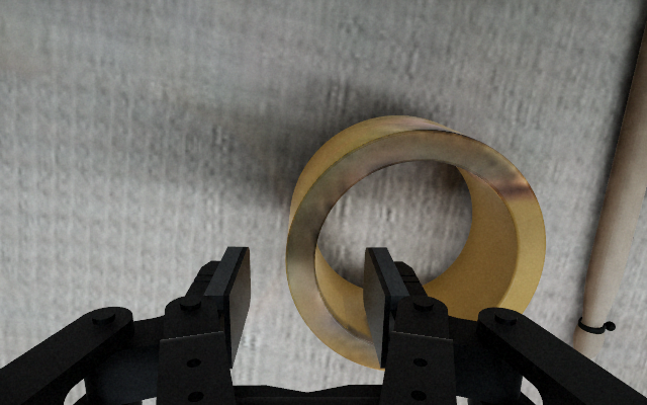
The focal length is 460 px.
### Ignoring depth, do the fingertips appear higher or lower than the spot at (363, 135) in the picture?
Lower.

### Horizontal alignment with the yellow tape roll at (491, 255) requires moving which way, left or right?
Right.

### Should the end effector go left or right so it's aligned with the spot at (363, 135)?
Right.

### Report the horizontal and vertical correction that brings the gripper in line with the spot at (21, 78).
Left: 11.7 cm, up: 6.3 cm.

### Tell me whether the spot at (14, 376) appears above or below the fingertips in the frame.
Below.

